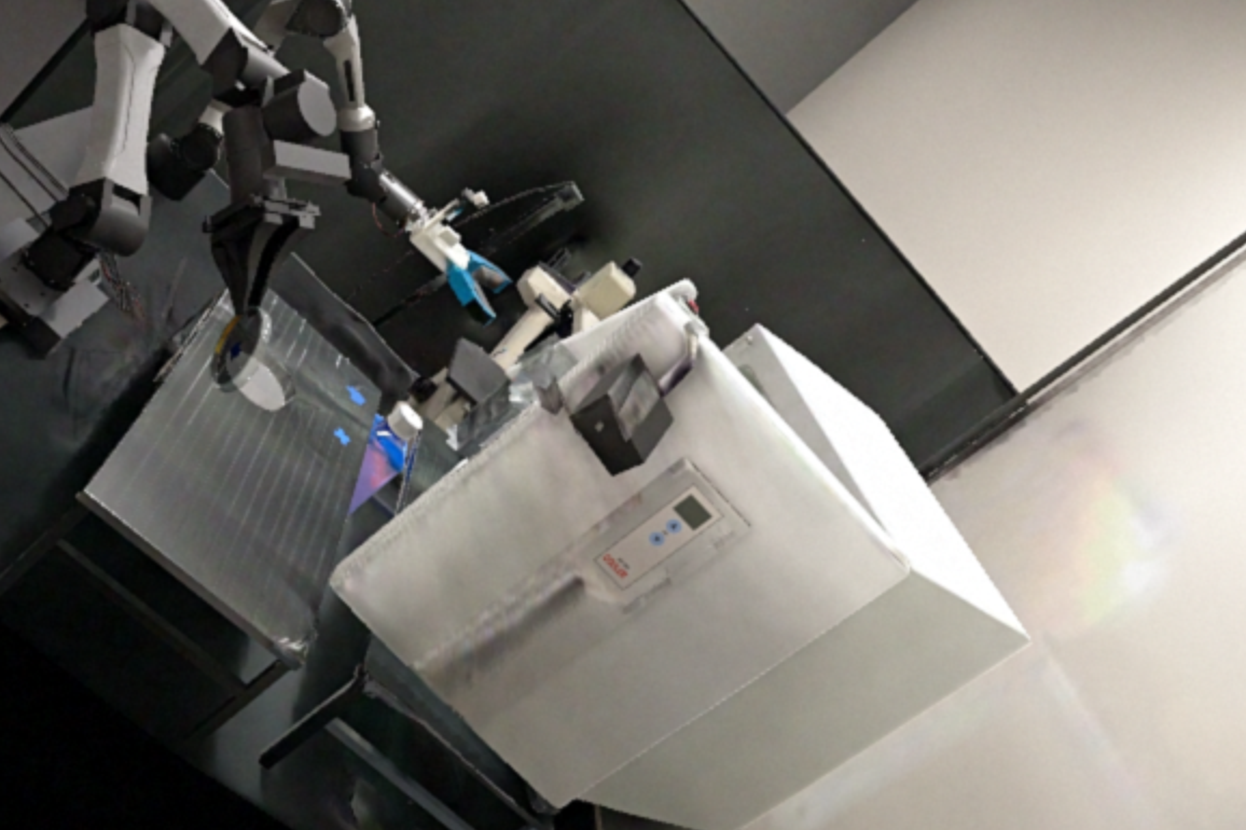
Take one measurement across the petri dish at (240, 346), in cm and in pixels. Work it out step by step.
Real size ~ 9.3 cm
Endpoints: (220, 389), (260, 308)
Apparent size = sqrt((260 - 220)**2 + (389 - 308)**2) = 90 px
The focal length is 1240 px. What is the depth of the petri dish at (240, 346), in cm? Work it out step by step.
Distance from the camera = focal length * real size / apparent size = 1240 * 9.3 / 90 = 128.1 cm
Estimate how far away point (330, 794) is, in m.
1.304
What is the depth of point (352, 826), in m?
1.298
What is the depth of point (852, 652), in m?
1.241
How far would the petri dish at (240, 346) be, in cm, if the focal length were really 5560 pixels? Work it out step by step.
Distance from the camera = focal length * real size / apparent size = 5560 * 9.3 / 90 = 574.5 cm
